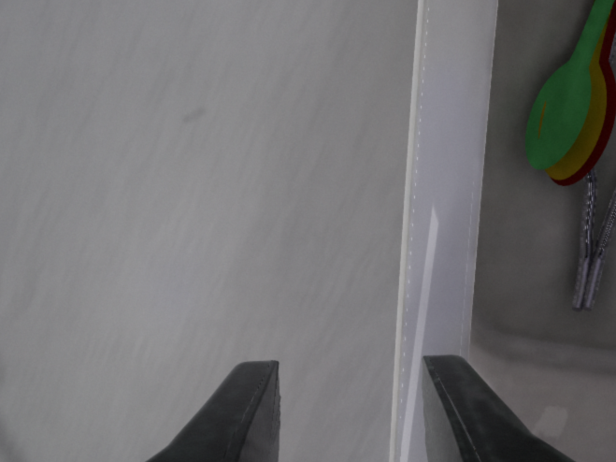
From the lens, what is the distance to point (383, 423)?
392 mm

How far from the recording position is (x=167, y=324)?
1.274ft

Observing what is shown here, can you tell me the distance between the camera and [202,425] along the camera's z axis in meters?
0.116

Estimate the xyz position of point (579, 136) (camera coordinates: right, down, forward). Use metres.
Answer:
(0.093, -0.032, 0.349)

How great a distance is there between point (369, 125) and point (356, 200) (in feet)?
0.090

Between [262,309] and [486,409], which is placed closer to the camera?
[486,409]

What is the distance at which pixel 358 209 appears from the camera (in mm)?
374

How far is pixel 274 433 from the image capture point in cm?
14.3

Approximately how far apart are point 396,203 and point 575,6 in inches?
3.63

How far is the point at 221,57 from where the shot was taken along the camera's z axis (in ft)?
1.195

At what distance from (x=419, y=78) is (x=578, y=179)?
18.2 centimetres

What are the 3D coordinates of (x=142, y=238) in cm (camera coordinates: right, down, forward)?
(-6.0, 0.3, 38.1)

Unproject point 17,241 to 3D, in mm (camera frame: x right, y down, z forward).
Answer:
(-106, 4, 384)

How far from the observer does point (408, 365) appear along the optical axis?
19.6 centimetres

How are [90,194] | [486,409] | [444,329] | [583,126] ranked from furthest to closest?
[90,194] → [583,126] → [444,329] → [486,409]

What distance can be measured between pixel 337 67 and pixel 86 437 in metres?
0.171

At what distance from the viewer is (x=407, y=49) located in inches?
14.16

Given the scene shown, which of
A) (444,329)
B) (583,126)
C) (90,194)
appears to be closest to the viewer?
(444,329)

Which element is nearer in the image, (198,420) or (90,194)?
(198,420)

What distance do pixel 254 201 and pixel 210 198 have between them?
0.016 meters

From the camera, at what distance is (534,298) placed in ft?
1.231

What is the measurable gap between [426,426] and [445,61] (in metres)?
0.068
